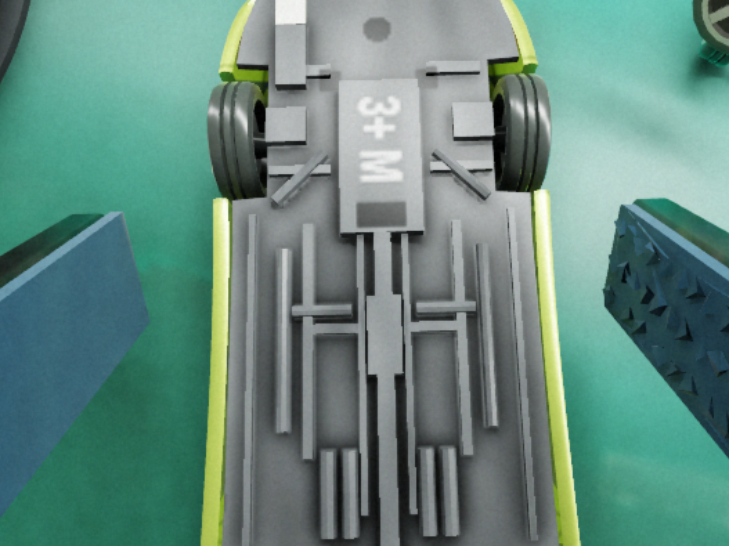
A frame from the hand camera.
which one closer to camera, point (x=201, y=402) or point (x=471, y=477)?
point (x=471, y=477)
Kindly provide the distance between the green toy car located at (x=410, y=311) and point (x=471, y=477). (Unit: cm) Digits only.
2.6
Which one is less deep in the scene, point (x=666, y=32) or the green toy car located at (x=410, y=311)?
green toy car located at (x=410, y=311)
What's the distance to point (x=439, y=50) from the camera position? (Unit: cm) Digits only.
9.8
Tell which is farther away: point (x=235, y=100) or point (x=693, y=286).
point (x=235, y=100)
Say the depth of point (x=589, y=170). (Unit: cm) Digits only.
13.0
